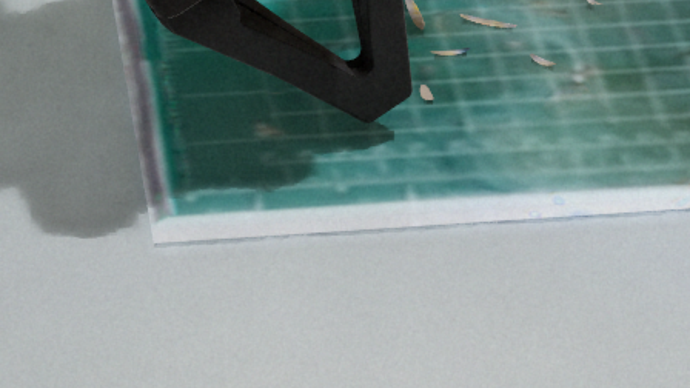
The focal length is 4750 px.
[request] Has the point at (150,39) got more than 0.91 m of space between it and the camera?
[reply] Yes.
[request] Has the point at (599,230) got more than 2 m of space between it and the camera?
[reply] No.
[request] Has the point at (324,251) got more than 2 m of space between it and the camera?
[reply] No.
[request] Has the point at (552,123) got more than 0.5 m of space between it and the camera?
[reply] Yes.
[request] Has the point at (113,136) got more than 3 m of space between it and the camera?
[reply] No.
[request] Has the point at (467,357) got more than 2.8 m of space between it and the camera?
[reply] No.
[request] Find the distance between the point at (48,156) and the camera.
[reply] 1.21 m.
